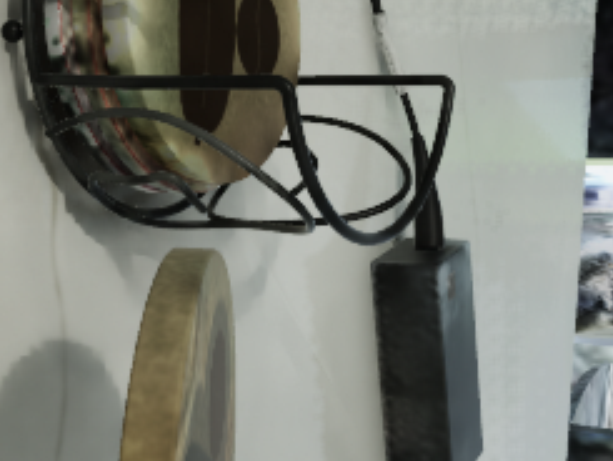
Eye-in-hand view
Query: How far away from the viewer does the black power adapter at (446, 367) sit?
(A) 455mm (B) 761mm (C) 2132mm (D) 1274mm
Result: (A)
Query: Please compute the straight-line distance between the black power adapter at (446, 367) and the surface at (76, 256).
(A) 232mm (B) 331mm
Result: (A)
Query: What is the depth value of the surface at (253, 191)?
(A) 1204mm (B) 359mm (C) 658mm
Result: (B)
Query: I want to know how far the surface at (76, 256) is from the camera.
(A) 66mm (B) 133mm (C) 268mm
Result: (C)
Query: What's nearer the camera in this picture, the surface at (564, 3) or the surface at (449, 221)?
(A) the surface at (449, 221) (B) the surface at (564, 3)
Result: (A)
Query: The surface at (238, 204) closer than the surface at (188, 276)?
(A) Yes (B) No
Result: (B)
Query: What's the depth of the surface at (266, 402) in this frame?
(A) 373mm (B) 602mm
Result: (A)
